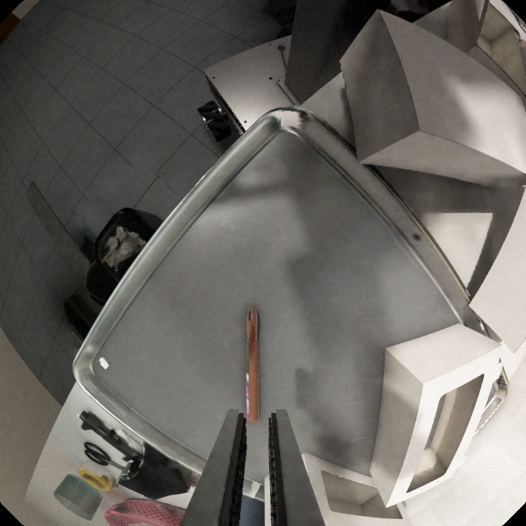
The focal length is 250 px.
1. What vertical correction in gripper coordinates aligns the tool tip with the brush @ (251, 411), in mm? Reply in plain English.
It's 83 millimeters down in the gripper's frame.
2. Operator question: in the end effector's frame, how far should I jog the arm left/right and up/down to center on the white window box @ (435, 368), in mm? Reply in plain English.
You'd move 168 millimeters right and 23 millimeters down.
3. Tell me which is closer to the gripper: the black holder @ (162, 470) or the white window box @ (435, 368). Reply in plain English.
Go with the white window box.
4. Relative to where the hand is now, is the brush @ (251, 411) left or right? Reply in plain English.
Left, judging by the image.
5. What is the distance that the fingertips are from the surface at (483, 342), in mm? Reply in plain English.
268 millimeters away.
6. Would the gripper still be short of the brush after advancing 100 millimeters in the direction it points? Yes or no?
Yes.
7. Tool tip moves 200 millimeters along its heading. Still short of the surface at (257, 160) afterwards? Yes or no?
No.
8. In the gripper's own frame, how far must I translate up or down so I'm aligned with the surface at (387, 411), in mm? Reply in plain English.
Shift 100 millimeters down.
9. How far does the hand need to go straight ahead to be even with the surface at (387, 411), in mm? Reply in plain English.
Roughly 156 millimeters.
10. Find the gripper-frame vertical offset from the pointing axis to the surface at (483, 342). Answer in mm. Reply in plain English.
It's 10 millimeters down.
